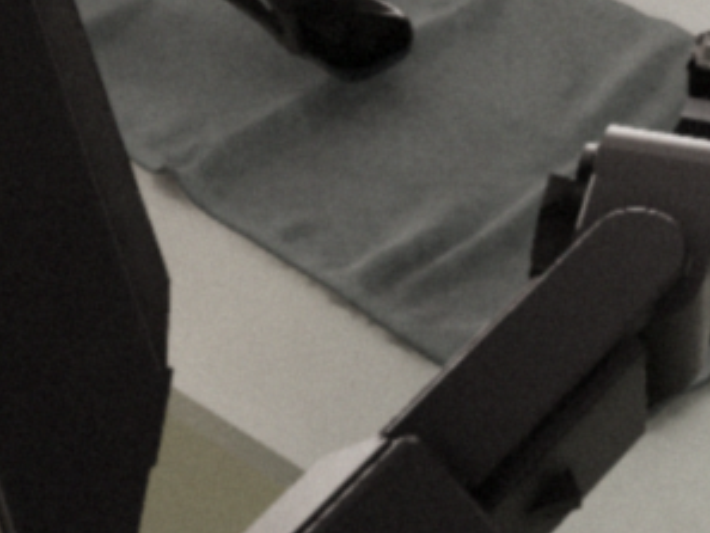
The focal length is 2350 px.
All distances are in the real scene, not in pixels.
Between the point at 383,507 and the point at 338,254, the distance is 59 cm.
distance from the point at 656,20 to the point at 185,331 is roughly 42 cm
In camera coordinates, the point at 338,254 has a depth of 142 cm.
